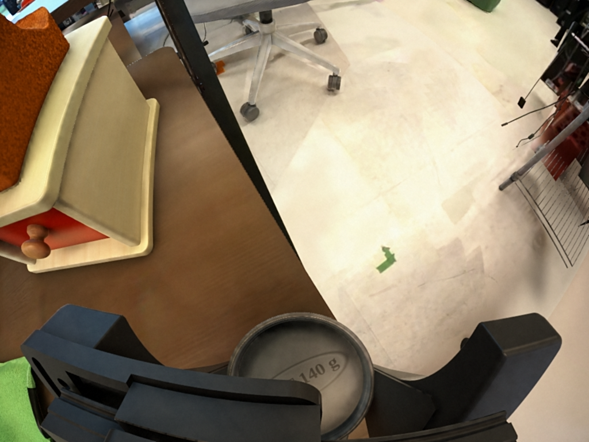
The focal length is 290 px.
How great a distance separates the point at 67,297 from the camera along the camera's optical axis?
182 mm

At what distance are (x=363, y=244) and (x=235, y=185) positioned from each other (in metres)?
0.768

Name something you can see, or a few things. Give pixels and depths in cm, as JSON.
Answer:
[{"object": "gray chair", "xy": [271, 36], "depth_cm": 101.0}]

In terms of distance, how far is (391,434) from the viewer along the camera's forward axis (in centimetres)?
8.1

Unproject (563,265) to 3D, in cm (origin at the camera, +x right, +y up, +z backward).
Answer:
(120.6, -19.9, -86.4)

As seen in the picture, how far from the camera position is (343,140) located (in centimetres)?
105.3

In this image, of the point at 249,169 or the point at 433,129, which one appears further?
the point at 433,129

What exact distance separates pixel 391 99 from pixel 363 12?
770 mm

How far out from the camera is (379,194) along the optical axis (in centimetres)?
97.8

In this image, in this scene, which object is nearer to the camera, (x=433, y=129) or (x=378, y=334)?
(x=378, y=334)

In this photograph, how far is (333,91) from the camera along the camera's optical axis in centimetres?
113.7

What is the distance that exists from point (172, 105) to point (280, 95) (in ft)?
3.250

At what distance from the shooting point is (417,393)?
68 mm

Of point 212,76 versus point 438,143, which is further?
point 438,143

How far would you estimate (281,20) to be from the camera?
4.382 ft

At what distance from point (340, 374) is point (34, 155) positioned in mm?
183

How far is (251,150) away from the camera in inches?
41.08

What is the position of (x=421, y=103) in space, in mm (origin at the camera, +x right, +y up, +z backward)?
(571, 524, -1120)
